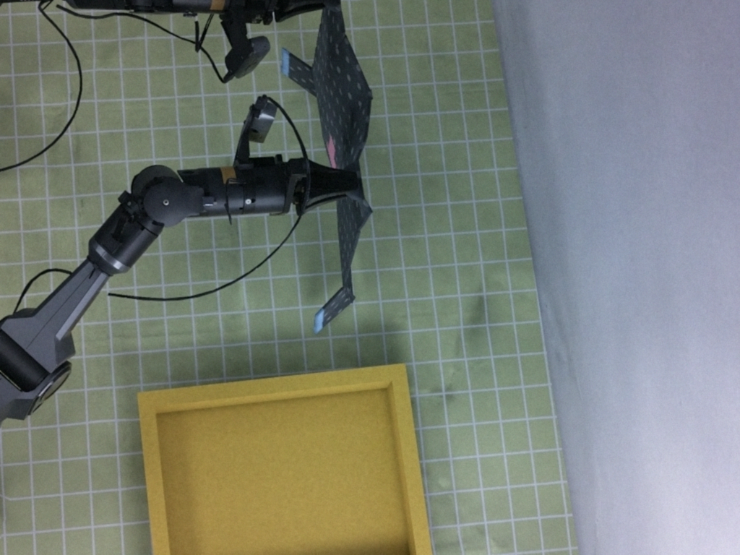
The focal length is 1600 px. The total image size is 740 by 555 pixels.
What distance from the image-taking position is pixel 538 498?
2285mm

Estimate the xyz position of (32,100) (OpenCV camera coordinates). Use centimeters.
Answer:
(-49.2, -25.8, 233.8)

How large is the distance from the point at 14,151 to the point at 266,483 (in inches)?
23.72

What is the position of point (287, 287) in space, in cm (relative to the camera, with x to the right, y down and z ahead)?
(-12.0, 1.4, 231.7)

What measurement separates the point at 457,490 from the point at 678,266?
64.8cm

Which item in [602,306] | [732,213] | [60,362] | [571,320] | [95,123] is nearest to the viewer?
[732,213]

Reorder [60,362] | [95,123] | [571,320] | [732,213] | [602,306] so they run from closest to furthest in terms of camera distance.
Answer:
[732,213] → [60,362] → [602,306] → [571,320] → [95,123]

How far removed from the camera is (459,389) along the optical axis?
2310 millimetres

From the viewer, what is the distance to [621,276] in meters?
1.95

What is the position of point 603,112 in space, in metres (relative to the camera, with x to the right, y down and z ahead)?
(0.286, -0.202, 1.959)

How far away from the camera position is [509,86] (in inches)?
94.65

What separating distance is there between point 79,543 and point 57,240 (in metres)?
0.43

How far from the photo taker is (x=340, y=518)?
7.338ft

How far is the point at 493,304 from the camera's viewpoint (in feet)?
7.70

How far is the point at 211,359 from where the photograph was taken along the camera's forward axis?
2.28 meters

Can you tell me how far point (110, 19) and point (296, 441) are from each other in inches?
27.11

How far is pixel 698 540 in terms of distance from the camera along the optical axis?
1.77 metres

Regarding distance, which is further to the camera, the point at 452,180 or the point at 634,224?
the point at 452,180

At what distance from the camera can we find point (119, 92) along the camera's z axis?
2358 millimetres

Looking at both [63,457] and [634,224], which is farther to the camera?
[63,457]

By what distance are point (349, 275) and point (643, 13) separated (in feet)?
2.19

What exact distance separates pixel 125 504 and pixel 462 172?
69.3cm

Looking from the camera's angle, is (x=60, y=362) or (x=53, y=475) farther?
(x=53, y=475)
